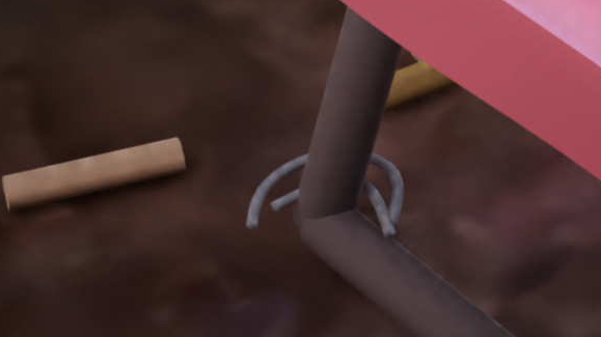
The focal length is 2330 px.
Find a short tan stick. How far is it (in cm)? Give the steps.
Pixel: (110, 176)
Opposite edges: (5, 193), (183, 153)
Apparent size = √((183 - 5)² + (193 - 153)²) = 182 px
Physical size ≈ 5.6 cm
Depth = focal length × physical size / apparent size = 2330 × 5.6 / 182 = 71.7 cm
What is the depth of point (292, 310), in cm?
68.0
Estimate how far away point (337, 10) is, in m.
0.787
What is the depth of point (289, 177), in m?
0.724
